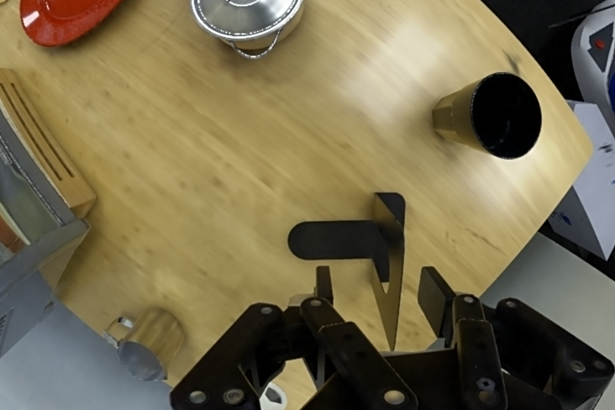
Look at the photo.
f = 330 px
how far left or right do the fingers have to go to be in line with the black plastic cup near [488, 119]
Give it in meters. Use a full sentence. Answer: Relative to the jaws, the side-to-side position of the black plastic cup near [488, 119] is 0.158 m right.
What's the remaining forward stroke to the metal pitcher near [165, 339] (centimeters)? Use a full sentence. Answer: Moving straight along its axis, the tool tip reaches the level of the metal pitcher near [165, 339] after 17.5 cm.
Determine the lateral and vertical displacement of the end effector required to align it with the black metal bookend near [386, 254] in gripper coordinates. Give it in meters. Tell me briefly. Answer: You'd move 0.056 m right and 0.070 m down.
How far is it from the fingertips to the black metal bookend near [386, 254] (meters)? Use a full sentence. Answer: The distance separating the black metal bookend near [386, 254] from the fingertips is 0.241 m.
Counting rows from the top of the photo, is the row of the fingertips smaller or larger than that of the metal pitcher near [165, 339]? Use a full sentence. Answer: The row number is smaller for the fingertips.
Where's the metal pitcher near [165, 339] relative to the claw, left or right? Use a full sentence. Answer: To center on the metal pitcher near [165, 339], the arm must translate left.
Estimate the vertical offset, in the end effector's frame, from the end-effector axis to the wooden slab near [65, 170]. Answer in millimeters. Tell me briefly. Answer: It's 58 mm up in the gripper's frame.
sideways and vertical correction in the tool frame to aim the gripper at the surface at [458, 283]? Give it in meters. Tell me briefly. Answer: The gripper should go 0.164 m right and 0.116 m down.
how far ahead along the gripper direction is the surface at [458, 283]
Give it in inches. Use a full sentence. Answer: Ignoring sideways offset, the surface at [458, 283] is ahead of the fingertips along the gripper's pointing direction by 8.9 in.
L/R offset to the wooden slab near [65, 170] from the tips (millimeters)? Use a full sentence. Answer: The side offset from the fingertips to the wooden slab near [65, 170] works out to 370 mm left.
